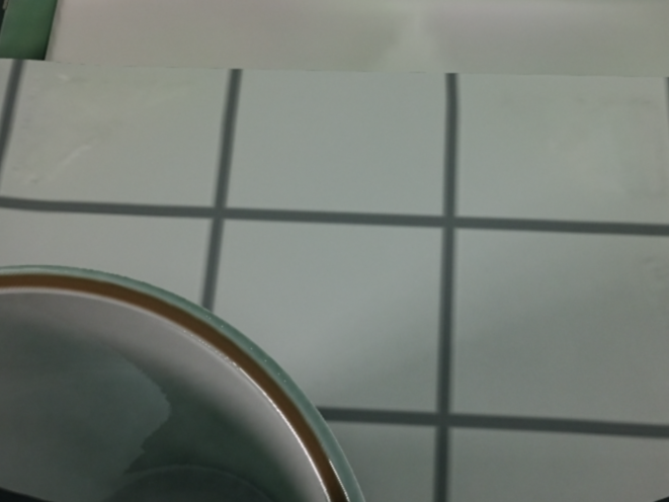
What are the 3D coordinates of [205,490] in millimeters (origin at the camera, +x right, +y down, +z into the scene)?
(-22, 42, 144)

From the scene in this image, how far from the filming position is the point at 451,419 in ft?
0.49

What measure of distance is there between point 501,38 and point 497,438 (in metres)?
0.09

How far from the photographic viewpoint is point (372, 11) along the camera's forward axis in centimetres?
18.2

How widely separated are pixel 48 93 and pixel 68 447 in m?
0.09

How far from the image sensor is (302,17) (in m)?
0.18

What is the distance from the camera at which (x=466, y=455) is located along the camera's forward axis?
14.8 centimetres

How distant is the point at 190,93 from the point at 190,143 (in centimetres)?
1.2

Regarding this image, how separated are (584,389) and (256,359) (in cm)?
8.9

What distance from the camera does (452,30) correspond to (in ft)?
0.59

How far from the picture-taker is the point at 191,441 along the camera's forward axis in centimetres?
13.6

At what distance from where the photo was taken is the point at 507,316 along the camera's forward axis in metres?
0.16

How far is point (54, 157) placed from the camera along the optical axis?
0.18 meters

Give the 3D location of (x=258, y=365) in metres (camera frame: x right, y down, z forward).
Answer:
(-0.007, 0.011, 0.080)

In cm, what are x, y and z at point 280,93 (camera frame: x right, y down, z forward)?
(-1.1, -3.4, 17.7)

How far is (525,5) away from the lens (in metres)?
0.18
